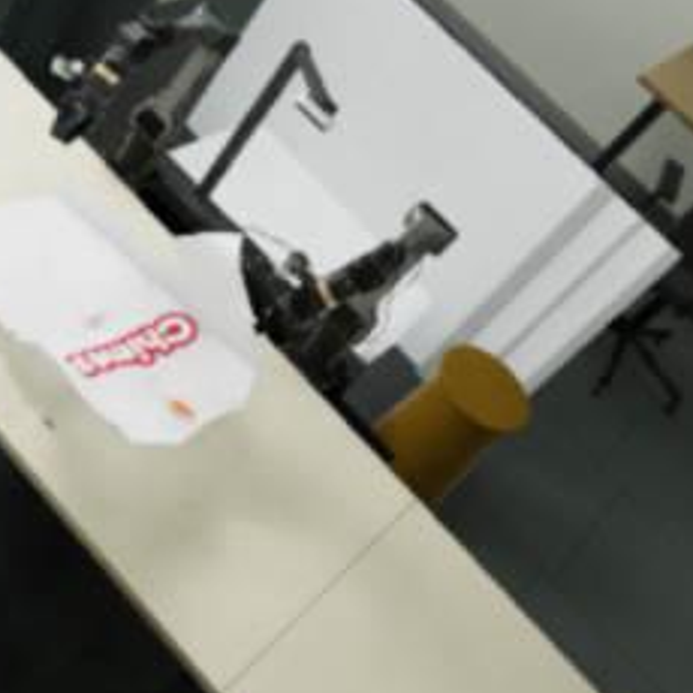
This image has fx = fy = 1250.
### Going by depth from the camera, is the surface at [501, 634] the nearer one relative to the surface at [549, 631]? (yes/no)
Yes

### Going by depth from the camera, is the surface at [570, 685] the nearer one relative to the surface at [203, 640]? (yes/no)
No

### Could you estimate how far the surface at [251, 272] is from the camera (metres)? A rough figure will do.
2.8

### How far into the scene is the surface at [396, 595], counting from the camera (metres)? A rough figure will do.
2.4

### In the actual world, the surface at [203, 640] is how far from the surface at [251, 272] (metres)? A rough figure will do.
0.9

